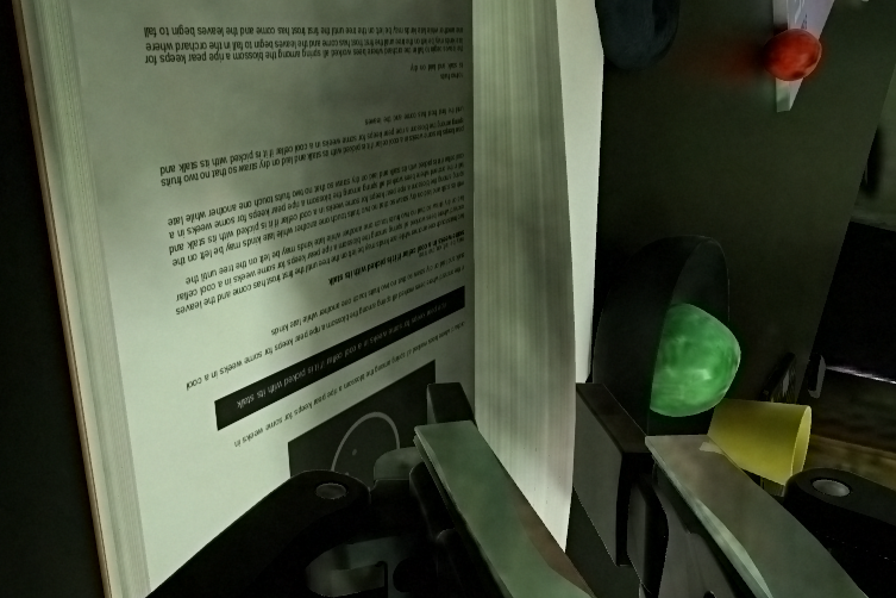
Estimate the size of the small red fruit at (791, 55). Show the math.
Actual span ≈ 4.6 cm
Endpoints: (780, 32), (803, 77)
Apparent span = √((803 - 780)² + (77 - 32)²) = 51 px
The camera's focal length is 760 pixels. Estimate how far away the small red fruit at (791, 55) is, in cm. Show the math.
Distance = focal length × actual span / apparent span = 760 × 4.6 / 51 = 68.5 cm
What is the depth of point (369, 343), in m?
0.267
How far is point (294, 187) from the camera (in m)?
0.227
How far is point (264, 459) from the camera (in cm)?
23.4
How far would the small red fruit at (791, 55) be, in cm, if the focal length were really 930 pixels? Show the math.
Distance = focal length × actual span / apparent span = 930 × 4.6 / 51 = 83.9 cm
